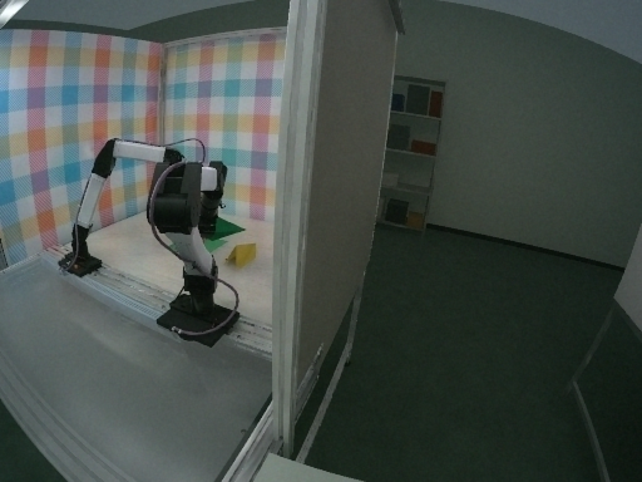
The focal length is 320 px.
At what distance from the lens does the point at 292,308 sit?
0.369 meters

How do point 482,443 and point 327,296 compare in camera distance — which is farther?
point 482,443

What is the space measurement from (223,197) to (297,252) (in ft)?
4.467

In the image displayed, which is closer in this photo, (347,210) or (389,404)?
(347,210)

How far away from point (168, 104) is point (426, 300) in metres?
2.279

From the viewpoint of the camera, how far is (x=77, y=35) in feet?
2.843

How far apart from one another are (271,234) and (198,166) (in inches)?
33.51

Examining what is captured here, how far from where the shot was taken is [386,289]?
8.291 feet

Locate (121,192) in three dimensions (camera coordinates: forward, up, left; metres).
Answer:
(1.402, 0.250, 1.038)

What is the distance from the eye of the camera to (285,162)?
0.309 metres

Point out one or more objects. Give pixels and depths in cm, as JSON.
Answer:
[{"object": "yellow paper plane", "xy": [250, 255], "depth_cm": 117.0}]

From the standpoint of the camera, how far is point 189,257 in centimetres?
65.0

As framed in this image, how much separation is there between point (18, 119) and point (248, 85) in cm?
105.2

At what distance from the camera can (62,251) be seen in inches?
39.99

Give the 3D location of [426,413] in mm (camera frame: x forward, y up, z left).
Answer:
(1375, -872, -536)

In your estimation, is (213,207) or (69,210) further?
(69,210)

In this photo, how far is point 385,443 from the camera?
121.0cm

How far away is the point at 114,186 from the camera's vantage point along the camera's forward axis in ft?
4.435
